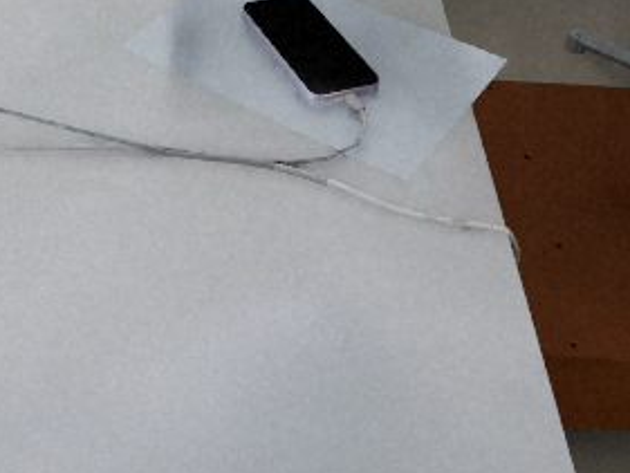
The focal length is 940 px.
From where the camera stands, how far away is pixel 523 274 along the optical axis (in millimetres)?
1334

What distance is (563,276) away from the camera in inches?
52.83

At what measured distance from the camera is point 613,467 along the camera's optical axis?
152.8 centimetres

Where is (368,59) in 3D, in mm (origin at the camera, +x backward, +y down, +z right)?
(-890, -166, 48)

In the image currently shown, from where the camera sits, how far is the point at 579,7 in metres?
2.476

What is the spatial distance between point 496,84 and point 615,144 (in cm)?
21.2

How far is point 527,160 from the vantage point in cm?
150.8

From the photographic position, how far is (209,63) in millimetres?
854

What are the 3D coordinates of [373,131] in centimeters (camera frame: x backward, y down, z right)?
(-81.6, -9.0, 4.8)

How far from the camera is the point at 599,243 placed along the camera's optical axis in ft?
4.589

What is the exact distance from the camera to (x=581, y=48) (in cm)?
231.1

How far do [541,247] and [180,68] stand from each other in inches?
27.73

